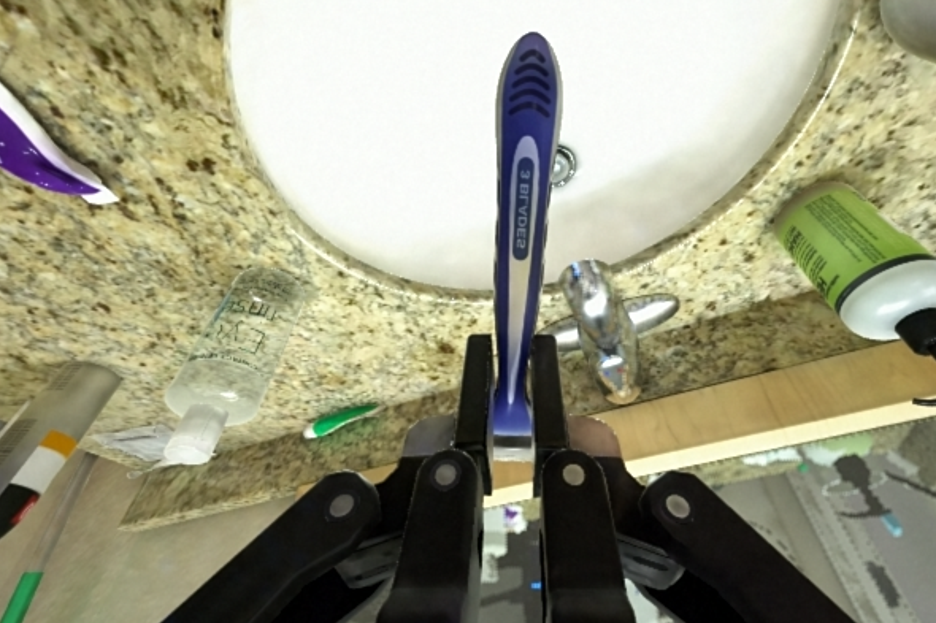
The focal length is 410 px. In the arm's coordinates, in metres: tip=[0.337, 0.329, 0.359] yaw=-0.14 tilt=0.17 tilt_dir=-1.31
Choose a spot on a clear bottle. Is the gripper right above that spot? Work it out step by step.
Clear bottle: pixel (248, 333)
Going straight down, the gripper lands at: (490, 36)
Gap right in the image ≈ -0.196 m
Gap up in the image ≈ -0.144 m
Image right, in the arm's axes = (cos(yaw), sin(yaw)) = (cos(-0.14), sin(-0.14)) = (0.990, -0.140)
Image up, in the arm's axes = (-sin(yaw), cos(yaw)) = (0.140, 0.990)
Move = gap right * image right + gap up * image up = -0.196 * (0.990, -0.140) + (-0.144) * (0.140, 0.990) = (-0.214, -0.115) m
New position = tip + move = (0.337, 0.329) + (-0.214, -0.115) = (0.123, 0.214) m
Distance to move = sqrt((-0.214)^2 + (-0.115)^2) = 0.243 m
Lined up (within 0.02 m)? 0.243 >= 0.02, so no
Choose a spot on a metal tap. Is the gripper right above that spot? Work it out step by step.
Metal tap: pixel (605, 322)
Going straight down, the gripper lands at: (490, 36)
Gap right in the image ≈ 0.078 m
Gap up in the image ≈ -0.147 m
Image right, in the arm's axes = (cos(yaw), sin(yaw)) = (cos(-0.14), sin(-0.14)) = (0.990, -0.140)
Image up, in the arm's axes = (-sin(yaw), cos(yaw)) = (0.140, 0.990)
Move = gap right * image right + gap up * image up = 0.078 * (0.990, -0.140) + (-0.147) * (0.140, 0.990) = (0.057, -0.156) m
New position = tip + move = (0.337, 0.329) + (0.057, -0.156) = (0.394, 0.173) m
Distance to move = sqrt(0.057^2 + (-0.156)^2) = 0.166 m
Lined up (within 0.02 m)? 0.166 >= 0.02, so no
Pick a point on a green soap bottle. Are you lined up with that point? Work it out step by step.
Green soap bottle: pixel (854, 278)
Going straight down, the gripper lands at: (490, 36)
Gap right in the image ≈ 0.243 m
Gap up in the image ≈ -0.096 m
Image right, in the arm's axes = (cos(yaw), sin(yaw)) = (cos(-0.14), sin(-0.14)) = (0.990, -0.140)
Image up, in the arm's axes = (-sin(yaw), cos(yaw)) = (0.140, 0.990)
Move = gap right * image right + gap up * image up = 0.243 * (0.990, -0.140) + (-0.096) * (0.140, 0.990) = (0.227, -0.129) m
New position = tip + move = (0.337, 0.329) + (0.227, -0.129) = (0.564, 0.200) m
Distance to move = sqrt(0.227^2 + (-0.129)^2) = 0.261 m
Lined up (within 0.02 m)? 0.261 >= 0.02, so no
